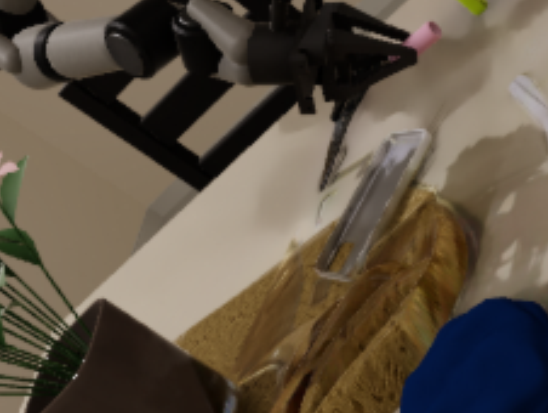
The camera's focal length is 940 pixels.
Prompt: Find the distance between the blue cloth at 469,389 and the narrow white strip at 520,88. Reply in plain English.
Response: Around 0.285 m.

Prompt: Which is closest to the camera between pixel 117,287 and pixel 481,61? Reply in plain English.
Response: Pixel 481,61 is nearer the lens.

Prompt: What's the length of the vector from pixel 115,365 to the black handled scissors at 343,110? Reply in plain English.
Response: About 0.386 m apart.

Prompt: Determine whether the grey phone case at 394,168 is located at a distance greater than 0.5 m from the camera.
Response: Yes

